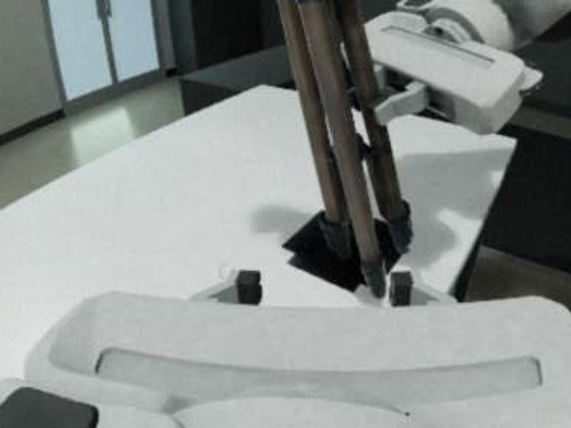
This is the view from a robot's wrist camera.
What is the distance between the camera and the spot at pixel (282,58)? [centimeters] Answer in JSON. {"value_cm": 171.1}
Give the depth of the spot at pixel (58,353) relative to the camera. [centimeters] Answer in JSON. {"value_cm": 11.0}
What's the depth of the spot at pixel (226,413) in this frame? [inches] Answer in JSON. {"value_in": 2.7}
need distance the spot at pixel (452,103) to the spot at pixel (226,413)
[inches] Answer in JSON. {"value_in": 11.5}
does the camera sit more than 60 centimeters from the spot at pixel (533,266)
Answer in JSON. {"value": true}
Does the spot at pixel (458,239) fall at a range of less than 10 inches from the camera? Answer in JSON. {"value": false}
